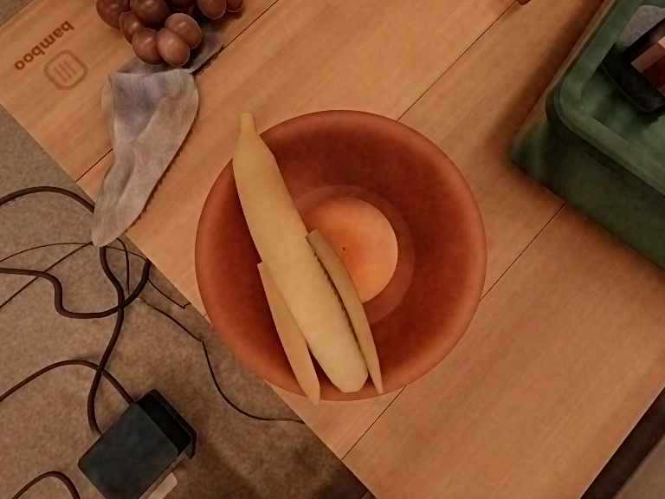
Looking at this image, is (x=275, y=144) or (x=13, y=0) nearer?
(x=275, y=144)

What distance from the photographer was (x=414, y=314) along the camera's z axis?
0.625 ft

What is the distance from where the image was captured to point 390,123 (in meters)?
0.16

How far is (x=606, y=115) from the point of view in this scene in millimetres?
222

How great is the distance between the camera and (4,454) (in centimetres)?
65.9

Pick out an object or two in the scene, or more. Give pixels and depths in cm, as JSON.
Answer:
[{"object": "peeled banana", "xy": [261, 186], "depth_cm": 14.0}]

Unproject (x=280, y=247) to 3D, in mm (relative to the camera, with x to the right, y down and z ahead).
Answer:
(-24, -1, 136)

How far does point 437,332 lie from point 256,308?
0.11 meters

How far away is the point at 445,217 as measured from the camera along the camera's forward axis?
17.5 centimetres

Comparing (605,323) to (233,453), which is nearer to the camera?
(605,323)

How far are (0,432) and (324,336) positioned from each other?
974 mm

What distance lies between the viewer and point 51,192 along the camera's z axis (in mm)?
717

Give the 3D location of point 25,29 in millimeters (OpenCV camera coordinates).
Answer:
(-259, -186, 252)

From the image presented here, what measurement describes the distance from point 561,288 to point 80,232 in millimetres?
927

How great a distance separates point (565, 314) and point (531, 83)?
0.20 m

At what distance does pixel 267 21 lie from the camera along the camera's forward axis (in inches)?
9.66

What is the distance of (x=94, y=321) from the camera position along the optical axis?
68.1 cm

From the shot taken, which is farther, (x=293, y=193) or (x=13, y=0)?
(x=13, y=0)
